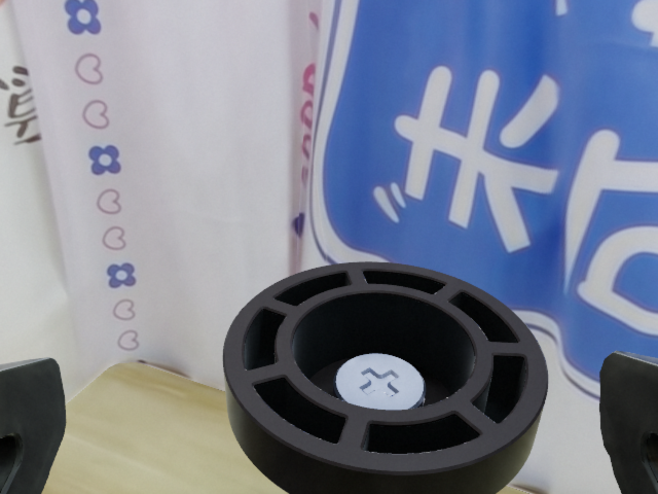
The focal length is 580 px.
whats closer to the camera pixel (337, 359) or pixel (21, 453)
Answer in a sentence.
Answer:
Between pixel (337, 359) and pixel (21, 453), the one closer to the camera is pixel (21, 453).
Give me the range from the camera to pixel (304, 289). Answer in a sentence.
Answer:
In this image, the depth of pixel (304, 289) is roughly 12.0 cm.
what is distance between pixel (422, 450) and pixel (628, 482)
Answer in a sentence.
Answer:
The Euclidean distance from pixel (422, 450) to pixel (628, 482) measures 3.2 cm.
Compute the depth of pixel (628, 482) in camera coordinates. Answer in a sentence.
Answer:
The z-distance from the camera to pixel (628, 482) is 8.8 cm.
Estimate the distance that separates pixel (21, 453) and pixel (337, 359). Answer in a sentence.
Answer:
Measured point to point, pixel (21, 453) and pixel (337, 359) are 6.0 cm apart.
